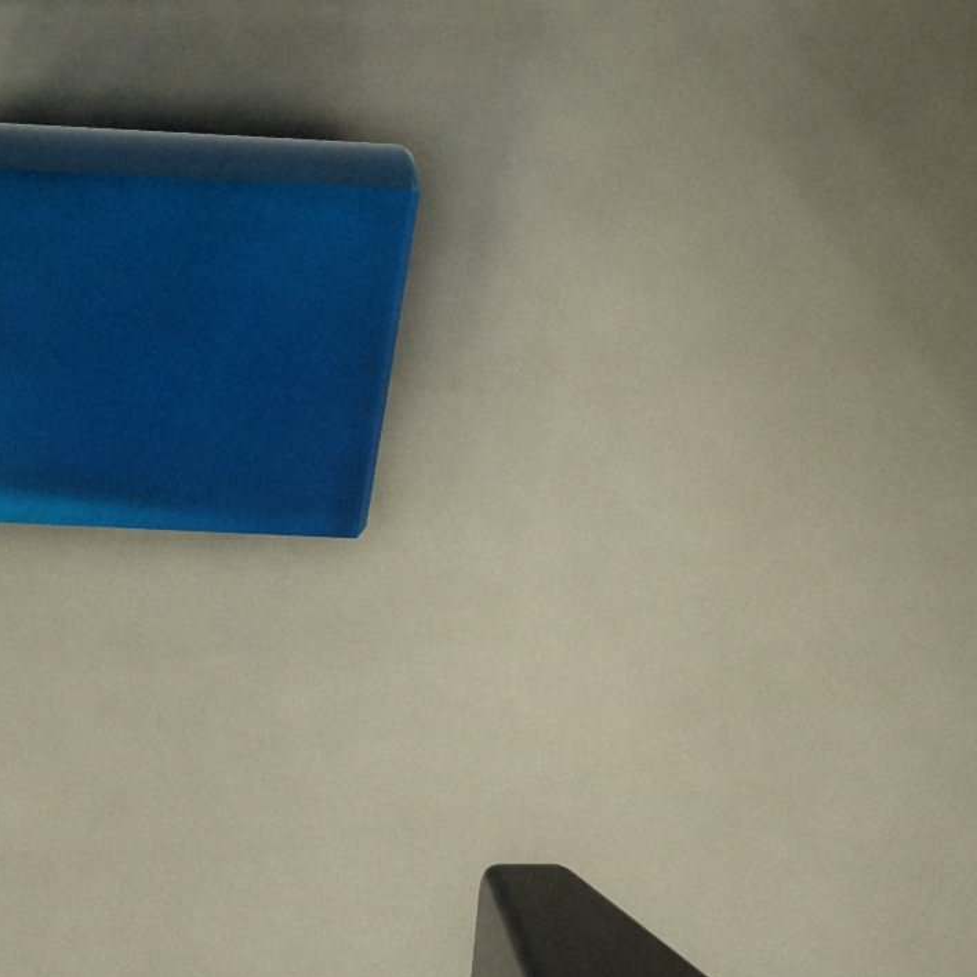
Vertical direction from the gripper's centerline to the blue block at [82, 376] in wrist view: Up.
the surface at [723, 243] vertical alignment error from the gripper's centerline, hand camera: Up by 1.5 cm.
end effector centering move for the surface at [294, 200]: Right by 1.0 cm, then up by 2.5 cm.
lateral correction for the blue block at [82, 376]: Left by 0.3 cm.
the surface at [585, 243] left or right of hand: Right.
